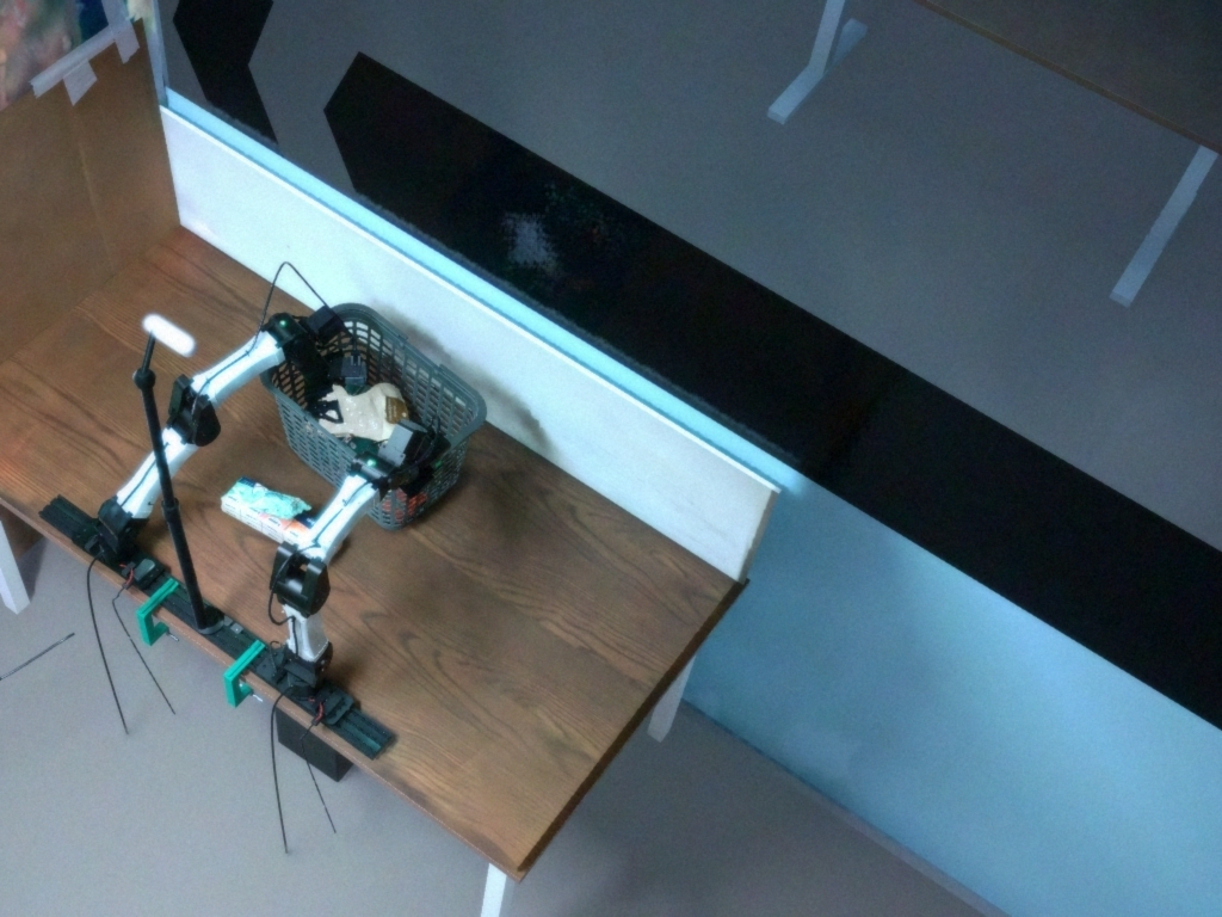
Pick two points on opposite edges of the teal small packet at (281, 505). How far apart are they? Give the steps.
Real span ≈ 11.4 cm
Edge pixels: (250, 498), (301, 511)
Span in pixels = sqrt((301 - 250)^2 + (511 - 498)^2) = 53 px
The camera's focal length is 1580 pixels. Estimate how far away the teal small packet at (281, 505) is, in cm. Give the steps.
Depth = focal length * real span / span in pixels = 1580 * 11.4 / 53 = 339.8 cm
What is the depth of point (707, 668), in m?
3.889
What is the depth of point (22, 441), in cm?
342.5
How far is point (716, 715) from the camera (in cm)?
402.3
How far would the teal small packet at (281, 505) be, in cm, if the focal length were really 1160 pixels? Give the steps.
Depth = focal length * real span / span in pixels = 1160 * 11.4 / 53 = 249.5 cm
